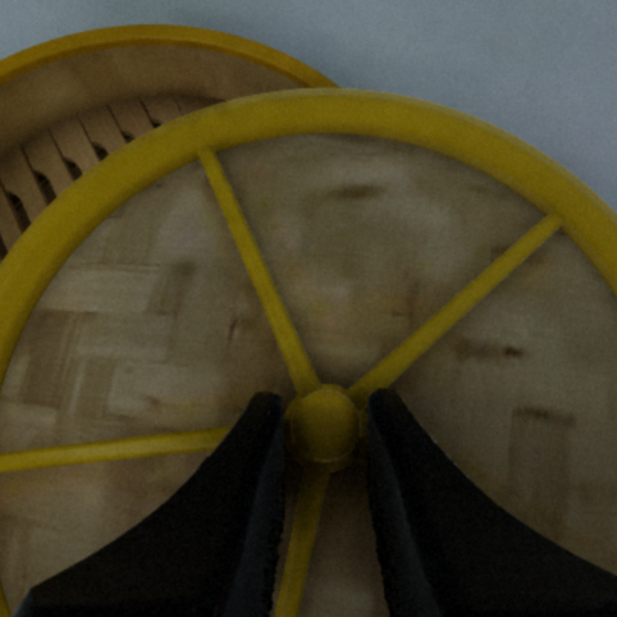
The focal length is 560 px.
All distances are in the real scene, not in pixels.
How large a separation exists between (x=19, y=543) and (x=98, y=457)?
0.03 metres

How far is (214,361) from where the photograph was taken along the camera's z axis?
13.8cm

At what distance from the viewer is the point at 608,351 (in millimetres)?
146

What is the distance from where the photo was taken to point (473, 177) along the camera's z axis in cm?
16.2

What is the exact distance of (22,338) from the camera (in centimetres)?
15.4

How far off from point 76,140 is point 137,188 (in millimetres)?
95

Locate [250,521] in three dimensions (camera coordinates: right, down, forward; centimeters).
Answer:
(-0.8, 2.9, 7.8)

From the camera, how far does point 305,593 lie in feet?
0.41

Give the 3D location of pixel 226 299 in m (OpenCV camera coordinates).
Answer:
(-0.021, -0.002, 0.143)

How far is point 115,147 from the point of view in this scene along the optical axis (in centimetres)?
23.7

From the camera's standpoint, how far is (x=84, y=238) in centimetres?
16.2

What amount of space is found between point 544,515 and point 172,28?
0.650ft

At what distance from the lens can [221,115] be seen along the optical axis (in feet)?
0.55

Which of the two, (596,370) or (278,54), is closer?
(596,370)

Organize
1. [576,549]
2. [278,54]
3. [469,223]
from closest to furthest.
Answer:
1. [576,549]
2. [469,223]
3. [278,54]

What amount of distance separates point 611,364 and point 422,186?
0.224ft

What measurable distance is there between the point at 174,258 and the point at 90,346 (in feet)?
0.10

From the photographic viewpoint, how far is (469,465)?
0.13 m

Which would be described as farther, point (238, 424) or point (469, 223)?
point (469, 223)

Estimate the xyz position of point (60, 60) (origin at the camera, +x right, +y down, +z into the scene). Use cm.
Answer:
(-9.3, -9.3, 21.0)

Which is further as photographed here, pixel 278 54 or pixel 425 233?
pixel 278 54

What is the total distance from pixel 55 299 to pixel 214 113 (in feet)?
0.23

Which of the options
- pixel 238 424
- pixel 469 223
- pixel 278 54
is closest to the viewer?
pixel 238 424
